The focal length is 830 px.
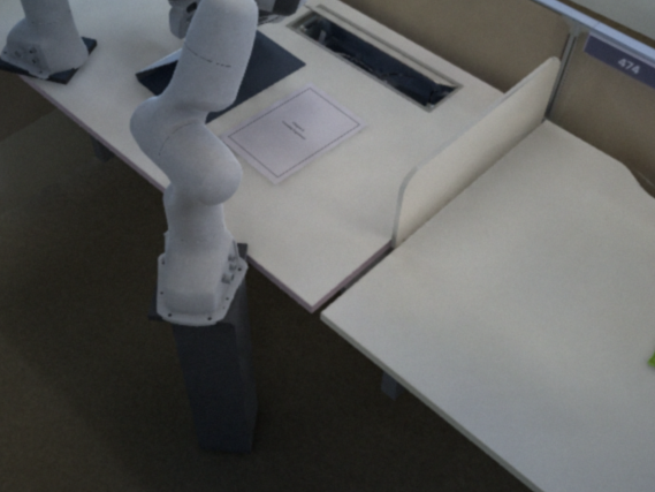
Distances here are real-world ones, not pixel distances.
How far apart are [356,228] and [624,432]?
26.44 inches

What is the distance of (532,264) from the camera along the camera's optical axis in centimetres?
176.2

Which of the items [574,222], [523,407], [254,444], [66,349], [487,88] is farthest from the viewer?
[66,349]

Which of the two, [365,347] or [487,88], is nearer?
[365,347]

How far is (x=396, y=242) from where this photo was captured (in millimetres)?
1800

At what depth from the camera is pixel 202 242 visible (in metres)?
1.595

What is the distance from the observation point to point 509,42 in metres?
2.035

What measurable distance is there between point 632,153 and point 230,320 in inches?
40.13

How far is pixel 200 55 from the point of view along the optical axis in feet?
4.365

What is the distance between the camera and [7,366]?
242.6 cm

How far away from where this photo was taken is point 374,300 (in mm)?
1697

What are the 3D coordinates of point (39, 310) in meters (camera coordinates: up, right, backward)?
(-0.200, -0.891, -2.553)

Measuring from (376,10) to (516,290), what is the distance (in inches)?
38.18

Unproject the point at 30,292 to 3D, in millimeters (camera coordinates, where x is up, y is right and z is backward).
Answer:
(-145, -935, -2596)

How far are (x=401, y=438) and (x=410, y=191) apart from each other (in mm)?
892

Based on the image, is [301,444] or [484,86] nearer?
[484,86]

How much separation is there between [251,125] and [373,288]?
0.557 m

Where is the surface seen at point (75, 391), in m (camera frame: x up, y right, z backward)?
(-0.418, -0.727, -2.381)

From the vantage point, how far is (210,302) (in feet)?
5.330

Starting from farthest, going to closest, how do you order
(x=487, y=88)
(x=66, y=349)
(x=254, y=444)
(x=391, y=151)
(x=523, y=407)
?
1. (x=66, y=349)
2. (x=254, y=444)
3. (x=487, y=88)
4. (x=391, y=151)
5. (x=523, y=407)

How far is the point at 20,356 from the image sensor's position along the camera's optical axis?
2449mm

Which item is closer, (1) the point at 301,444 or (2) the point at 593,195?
(2) the point at 593,195

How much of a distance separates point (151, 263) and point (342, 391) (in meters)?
0.763
